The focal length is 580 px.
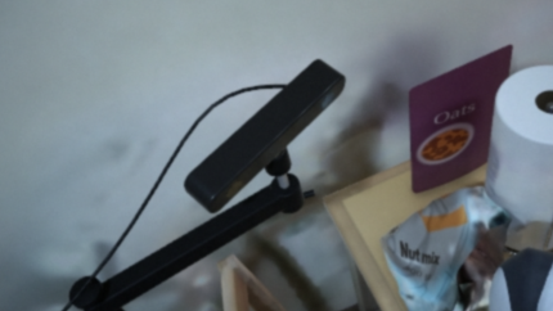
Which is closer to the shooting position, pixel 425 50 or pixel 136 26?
pixel 136 26

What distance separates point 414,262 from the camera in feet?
2.815

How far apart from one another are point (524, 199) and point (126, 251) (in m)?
0.717

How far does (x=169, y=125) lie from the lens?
0.930 metres

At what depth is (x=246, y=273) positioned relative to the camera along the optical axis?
0.941 meters

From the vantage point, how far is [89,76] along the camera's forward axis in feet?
2.673

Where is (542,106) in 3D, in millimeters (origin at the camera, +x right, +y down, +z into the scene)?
(363, -68, 789)

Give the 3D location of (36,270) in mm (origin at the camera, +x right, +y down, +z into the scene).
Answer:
(-440, 211, 1072)

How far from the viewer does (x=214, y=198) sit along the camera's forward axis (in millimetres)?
465

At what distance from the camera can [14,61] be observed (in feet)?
2.492

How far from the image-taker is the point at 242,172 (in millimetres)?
476

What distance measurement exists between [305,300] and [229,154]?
43.96 inches

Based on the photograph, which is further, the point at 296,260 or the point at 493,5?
the point at 296,260

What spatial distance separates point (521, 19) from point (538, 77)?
0.993 ft

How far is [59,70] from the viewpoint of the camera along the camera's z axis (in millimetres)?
792

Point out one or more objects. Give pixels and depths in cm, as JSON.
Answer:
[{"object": "wooden chair", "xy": [241, 298], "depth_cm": 89.9}, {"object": "purple cereal box", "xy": [450, 103], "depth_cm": 89.1}, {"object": "white paper towel roll", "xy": [520, 159], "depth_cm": 76.8}, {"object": "snack bag", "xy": [450, 235], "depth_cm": 85.7}]

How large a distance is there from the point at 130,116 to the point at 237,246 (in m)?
0.453

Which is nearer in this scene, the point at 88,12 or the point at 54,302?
the point at 88,12
